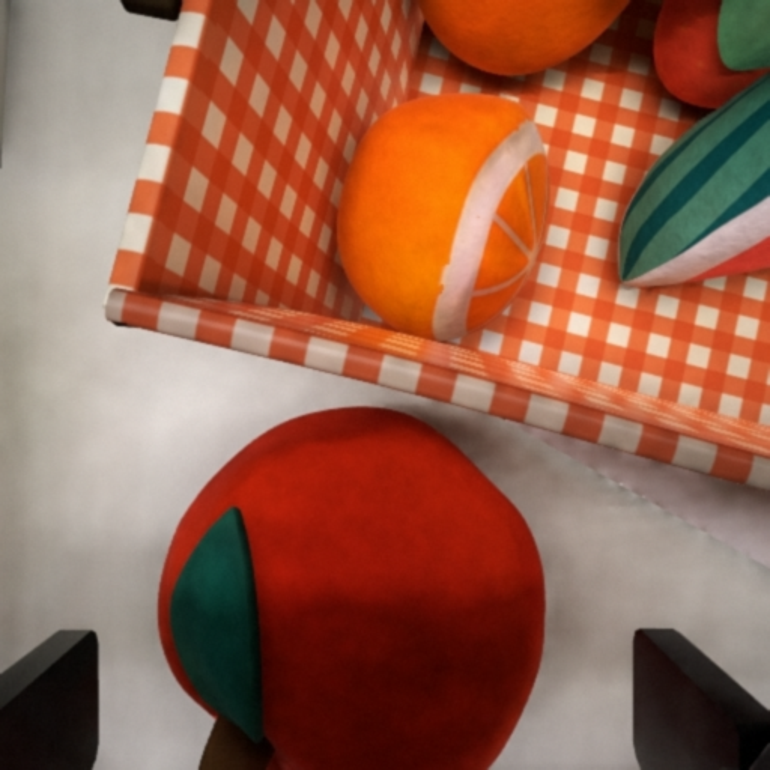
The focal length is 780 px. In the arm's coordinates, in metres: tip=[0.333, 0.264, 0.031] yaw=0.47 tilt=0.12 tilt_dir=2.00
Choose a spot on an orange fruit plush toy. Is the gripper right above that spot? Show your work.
Orange fruit plush toy: pixel (402, 227)
Where the gripper would land: (373, 605)
Gap right in the picture: about 0.005 m
Gap up in the picture: about 0.081 m
Picture right, in the arm's axes = (cos(yaw), sin(yaw)) = (cos(0.47), sin(0.47)) = (0.892, 0.453)
Picture up, in the arm's axes = (-sin(yaw), cos(yaw)) = (-0.453, 0.892)
Move = gap right * picture right + gap up * picture up = 0.005 * (0.892, 0.453) + 0.081 * (-0.453, 0.892) = (-0.032, 0.075) m
New position = tip + move = (0.333, 0.264) + (-0.032, 0.075) = (0.301, 0.339) m
Length of the move = sqrt((-0.032)^2 + 0.075^2) = 0.082 m
Lined up (within 0.02 m)? 0.082 >= 0.02, so no
